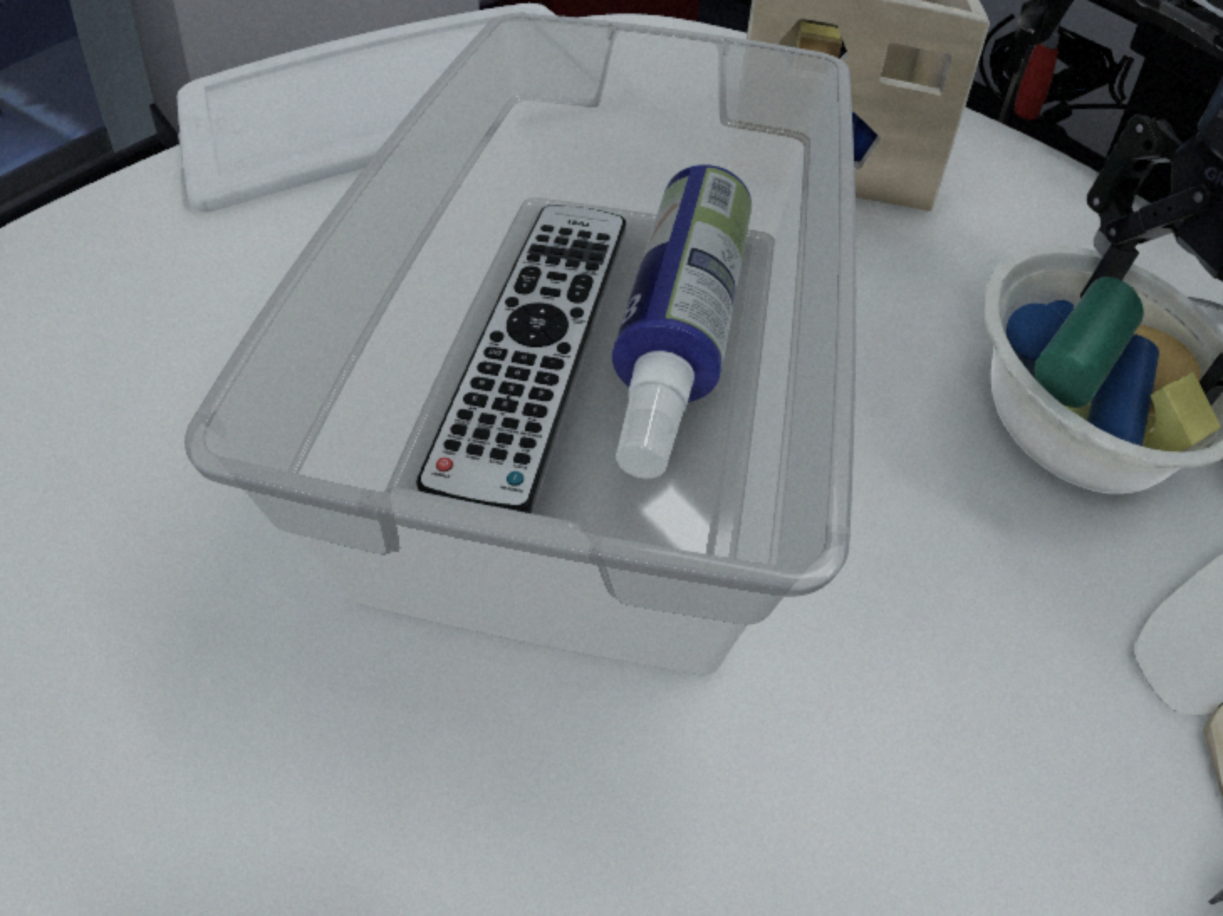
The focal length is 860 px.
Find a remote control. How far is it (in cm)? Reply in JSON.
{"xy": [529, 408], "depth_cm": 36.7}
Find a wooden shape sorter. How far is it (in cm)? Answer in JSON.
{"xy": [908, 72], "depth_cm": 60.4}
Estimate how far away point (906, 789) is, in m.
0.295
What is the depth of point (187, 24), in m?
1.328
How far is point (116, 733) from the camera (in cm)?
27.1
